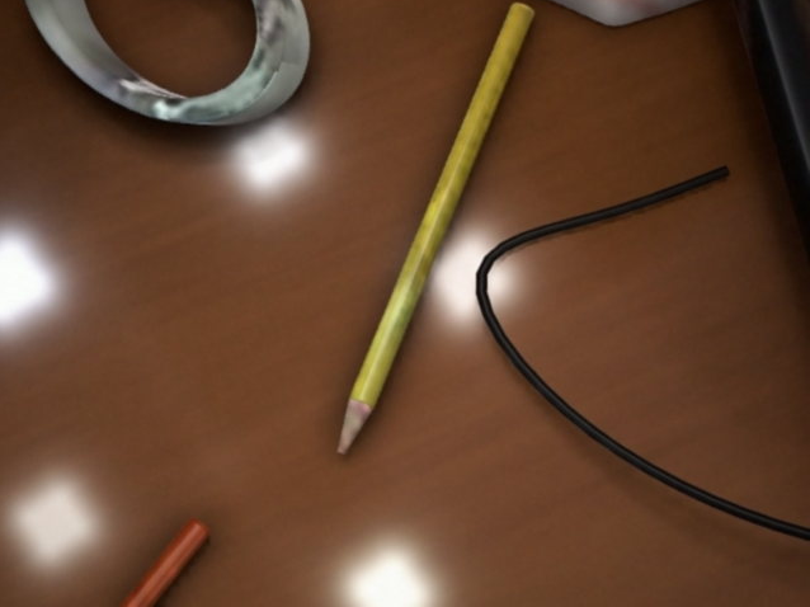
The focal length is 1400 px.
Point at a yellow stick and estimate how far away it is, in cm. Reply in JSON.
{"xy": [490, 79], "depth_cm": 42.5}
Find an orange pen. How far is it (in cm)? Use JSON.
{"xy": [192, 537], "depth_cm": 38.1}
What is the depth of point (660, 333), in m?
0.405
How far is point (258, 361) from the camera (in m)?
0.404
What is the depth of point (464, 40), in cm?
43.8
